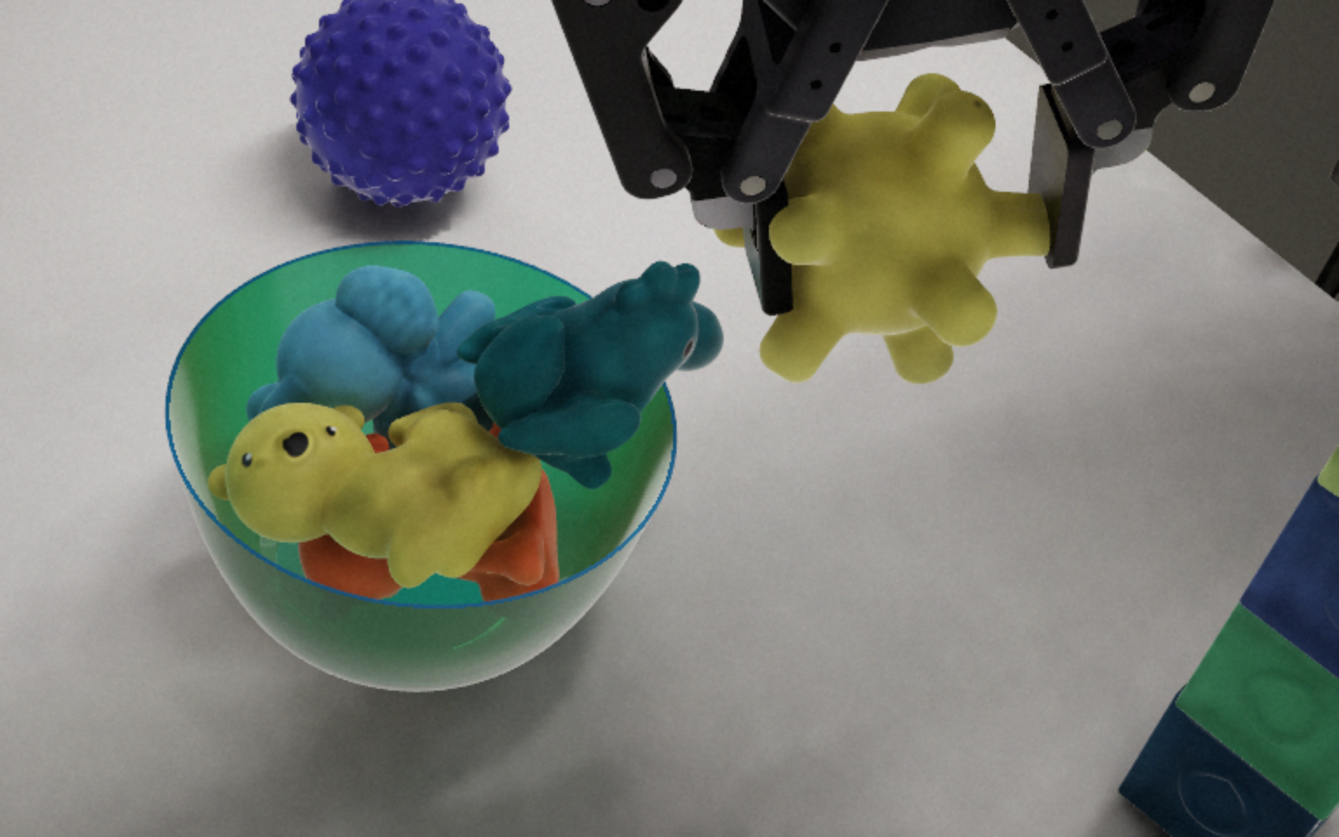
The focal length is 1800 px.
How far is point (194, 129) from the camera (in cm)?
73.9
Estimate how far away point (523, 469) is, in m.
0.55
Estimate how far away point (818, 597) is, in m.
0.62
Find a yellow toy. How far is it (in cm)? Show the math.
Position in the image: (886, 253)
Edge pixels: (903, 92), (903, 379)
Span in the image = 379 - 92 = 287 px
True span ≈ 6.5 cm
Depth = focal length × true span / span in the image = 1800 × 6.5 / 287 = 40.8 cm
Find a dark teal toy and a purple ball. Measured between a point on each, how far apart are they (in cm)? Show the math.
Dark teal toy: pixel (628, 340), depth ≈ 53.3 cm
Purple ball: pixel (360, 74), depth ≈ 66.8 cm
Offset in the image plane ≈ 14.7 cm
Depth offset = 66.8 - 53.3 = 13.5 cm
Total distance = √(offset in the image plane² + depth offset²) = √(14.7² + 13.5²) = 20.0 cm
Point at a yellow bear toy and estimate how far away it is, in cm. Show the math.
Position in the image: (370, 510)
Edge pixels: (244, 427), (510, 523)
Span in the image = √((510 - 244)² + (523 - 427)²) = 283 px
True span ≈ 8.5 cm
Depth = focal length × true span / span in the image = 1800 × 8.5 / 283 = 54.1 cm
